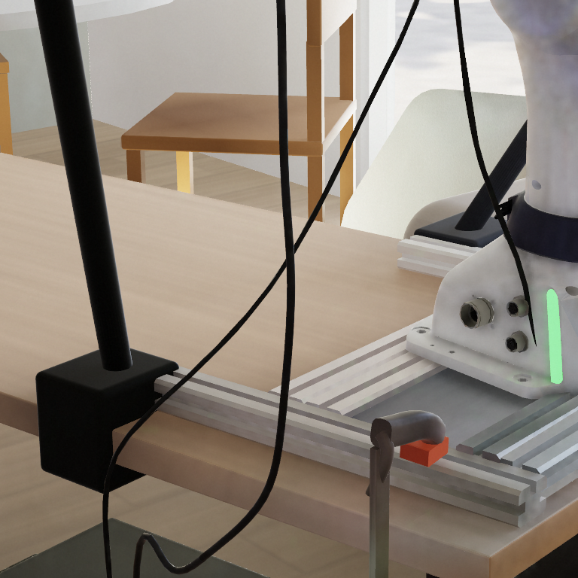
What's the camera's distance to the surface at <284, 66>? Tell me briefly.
The depth is 0.879 meters.

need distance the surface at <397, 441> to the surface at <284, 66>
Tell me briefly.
It comes to 0.381 meters.

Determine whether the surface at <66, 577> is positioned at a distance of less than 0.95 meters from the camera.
no

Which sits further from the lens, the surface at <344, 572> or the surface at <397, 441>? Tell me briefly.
Farther: the surface at <344, 572>

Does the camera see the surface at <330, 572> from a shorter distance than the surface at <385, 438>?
no

